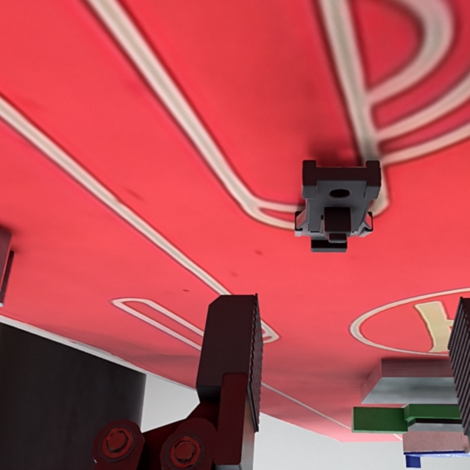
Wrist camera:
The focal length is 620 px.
Is the gap between the fingertips and the green platform at [394, 420] smaller than 19 cm? Write 1 for yes and 0 for no. 0
So is the point at [23, 436] left of the fingers, or right of them? left
Am I closer to the point at [12, 394] or to the black clip? black clip
Give the distance from the end effector fingertips to the point at [334, 178]. (in centimetres) 2.7
